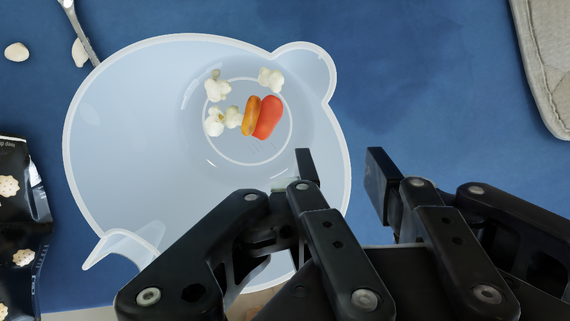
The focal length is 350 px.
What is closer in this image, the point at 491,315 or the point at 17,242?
the point at 491,315

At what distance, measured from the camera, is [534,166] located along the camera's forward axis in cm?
28.0

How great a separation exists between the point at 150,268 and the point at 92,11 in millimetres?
240

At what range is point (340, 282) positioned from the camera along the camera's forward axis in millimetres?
76

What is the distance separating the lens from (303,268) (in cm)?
9.0

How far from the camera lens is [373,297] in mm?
71

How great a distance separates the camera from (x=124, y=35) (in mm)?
258

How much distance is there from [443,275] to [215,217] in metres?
0.06

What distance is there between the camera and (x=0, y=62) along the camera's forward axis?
26.9cm

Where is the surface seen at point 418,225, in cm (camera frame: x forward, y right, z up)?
(10.2, 3.9, -1.9)

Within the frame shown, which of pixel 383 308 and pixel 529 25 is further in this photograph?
pixel 529 25

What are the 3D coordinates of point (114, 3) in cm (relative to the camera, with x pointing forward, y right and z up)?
(25.2, -12.2, 11.2)

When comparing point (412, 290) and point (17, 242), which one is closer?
point (412, 290)

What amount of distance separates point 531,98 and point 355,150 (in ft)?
0.44

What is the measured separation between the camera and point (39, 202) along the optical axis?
29.8cm

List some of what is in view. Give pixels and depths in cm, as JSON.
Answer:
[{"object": "orange sweet", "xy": [254, 102], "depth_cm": 25.2}, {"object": "silver spoon", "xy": [85, 41], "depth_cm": 25.3}, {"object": "popcorn", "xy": [216, 117], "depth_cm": 26.5}, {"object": "red sweet", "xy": [266, 125], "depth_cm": 26.6}]

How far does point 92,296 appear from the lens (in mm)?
343
